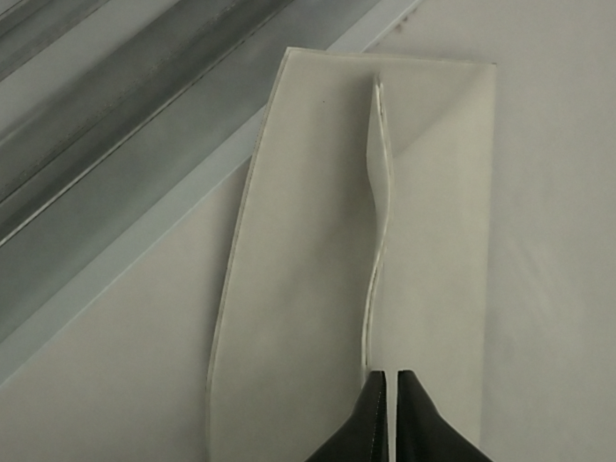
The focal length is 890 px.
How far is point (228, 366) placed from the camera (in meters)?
0.226

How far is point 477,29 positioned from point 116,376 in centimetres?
14.7

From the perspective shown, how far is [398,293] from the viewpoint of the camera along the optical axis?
25.4 cm

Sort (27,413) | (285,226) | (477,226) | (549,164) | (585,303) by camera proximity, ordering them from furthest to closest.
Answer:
(585,303)
(549,164)
(477,226)
(285,226)
(27,413)

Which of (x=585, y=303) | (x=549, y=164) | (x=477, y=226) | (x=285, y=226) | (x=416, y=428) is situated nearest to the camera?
(x=416, y=428)

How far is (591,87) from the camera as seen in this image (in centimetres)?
30.5

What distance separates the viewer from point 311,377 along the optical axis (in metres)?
0.244

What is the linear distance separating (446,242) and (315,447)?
0.235 feet

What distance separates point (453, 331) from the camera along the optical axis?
0.274 m

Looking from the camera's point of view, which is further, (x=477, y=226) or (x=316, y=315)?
(x=477, y=226)

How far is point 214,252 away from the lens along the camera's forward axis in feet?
0.734

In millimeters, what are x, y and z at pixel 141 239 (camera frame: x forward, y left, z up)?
(220, 41, -2)

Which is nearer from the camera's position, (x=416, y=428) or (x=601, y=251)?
(x=416, y=428)

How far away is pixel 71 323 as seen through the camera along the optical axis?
0.204 m

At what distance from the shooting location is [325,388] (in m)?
0.248

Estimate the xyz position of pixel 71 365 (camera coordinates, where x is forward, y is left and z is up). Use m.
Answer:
(0.206, 0.053, -0.030)

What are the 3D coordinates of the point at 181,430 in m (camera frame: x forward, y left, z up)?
(0.225, 0.032, -0.050)

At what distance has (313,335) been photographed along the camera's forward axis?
24.3 centimetres

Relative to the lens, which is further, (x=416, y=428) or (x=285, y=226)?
(x=285, y=226)

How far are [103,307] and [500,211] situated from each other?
13.6cm

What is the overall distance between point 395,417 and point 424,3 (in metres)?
0.121

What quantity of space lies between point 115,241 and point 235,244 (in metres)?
0.034

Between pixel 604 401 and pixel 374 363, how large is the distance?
0.515 feet
